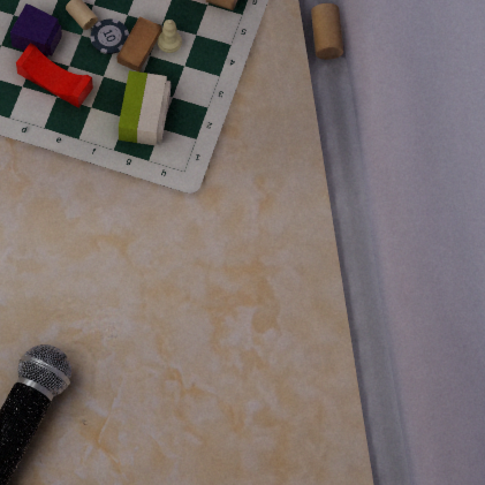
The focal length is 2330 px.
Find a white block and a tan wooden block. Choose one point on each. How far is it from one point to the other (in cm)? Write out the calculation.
White block: pixel (151, 131), depth ≈ 231.7 cm
Tan wooden block: pixel (137, 58), depth ≈ 237.3 cm
Difference across the image ≈ 7.6 cm
Depth difference = 237.3 - 231.7 = 5.6 cm
Straight-line distance = sqrt(difference across the image^2 + depth difference^2) = sqrt(7.6^2 + 5.6^2) = 9.4 cm
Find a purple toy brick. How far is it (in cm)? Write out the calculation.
Location: (24, 33)
Opposite edges: (15, 22), (57, 43)
Size in the image = sqrt((57 - 15)^2 + (43 - 22)^2) = 47 px
Actual size ≈ 4.9 cm
Depth = focal length * actual size / size in the image = 2330 * 4.9 / 47 = 242.9 cm
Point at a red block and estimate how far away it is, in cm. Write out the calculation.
Location: (47, 80)
Opposite edges: (20, 56), (88, 94)
Size in the image = sqrt((88 - 20)^2 + (94 - 56)^2) = 78 px
Actual size ≈ 7.9 cm
Depth = focal length * actual size / size in the image = 2330 * 7.9 / 78 = 236.0 cm
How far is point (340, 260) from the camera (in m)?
2.299
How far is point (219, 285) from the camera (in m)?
2.279
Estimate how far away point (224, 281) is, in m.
2.281
